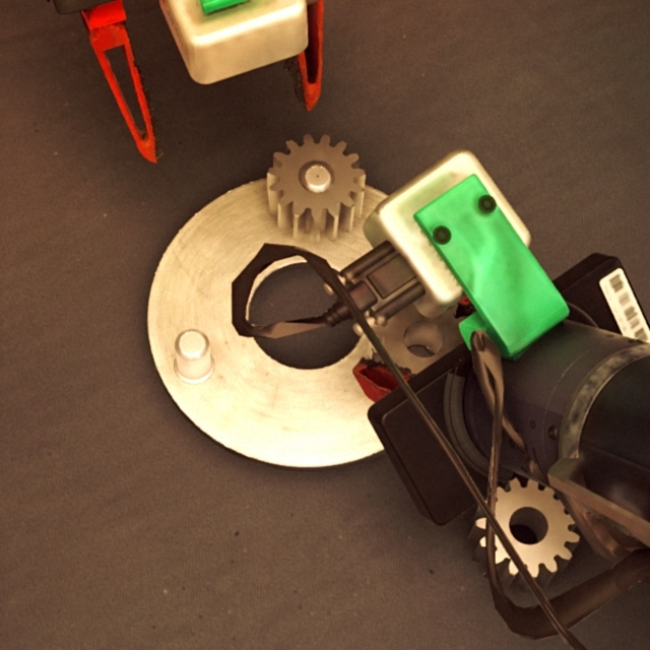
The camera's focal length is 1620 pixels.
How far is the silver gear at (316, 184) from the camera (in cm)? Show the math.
Physical size ≈ 4.4 cm
Edge pixels: (316, 144), (316, 245)
Size in the image = 245 - 144 = 101 px
Distance = focal length · physical size / size in the image = 1620 · 4.4 / 101 = 70.6 cm
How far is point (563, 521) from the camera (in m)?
0.651
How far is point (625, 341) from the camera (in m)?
0.524
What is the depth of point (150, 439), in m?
0.685
